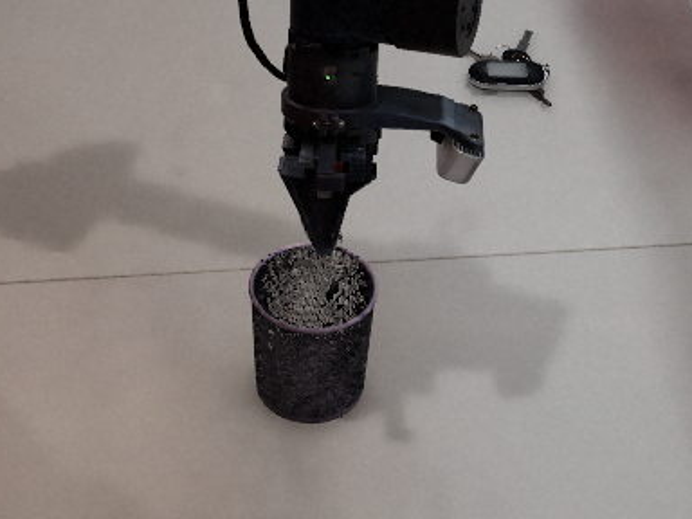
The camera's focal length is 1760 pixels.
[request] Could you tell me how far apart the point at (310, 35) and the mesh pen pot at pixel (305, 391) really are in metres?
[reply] 0.28 meters
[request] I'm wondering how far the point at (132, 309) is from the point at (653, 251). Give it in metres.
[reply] 0.42 meters
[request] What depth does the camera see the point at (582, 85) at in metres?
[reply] 1.57 meters
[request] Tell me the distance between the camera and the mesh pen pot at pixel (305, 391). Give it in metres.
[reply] 1.24 meters
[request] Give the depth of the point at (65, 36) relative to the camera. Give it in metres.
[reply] 1.59 meters
